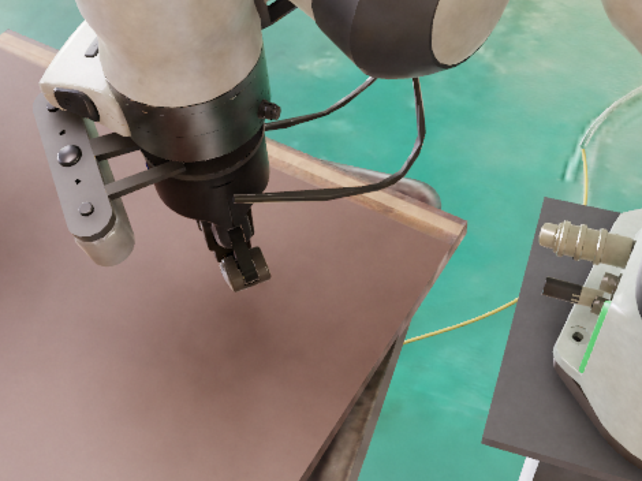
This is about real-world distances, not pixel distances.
distance from the point at (x=235, y=141) to the point at (x=134, y=411): 26.1 centimeters
spatial distance the point at (x=213, y=168) to the point at (x=324, y=414): 22.3 centimeters
distance camera to the point at (x=568, y=308): 64.3 centimeters
farther item, the point at (x=511, y=368) vs the point at (x=235, y=141): the point at (x=511, y=368)
the point at (x=134, y=411) distance to camera: 61.7 centimeters
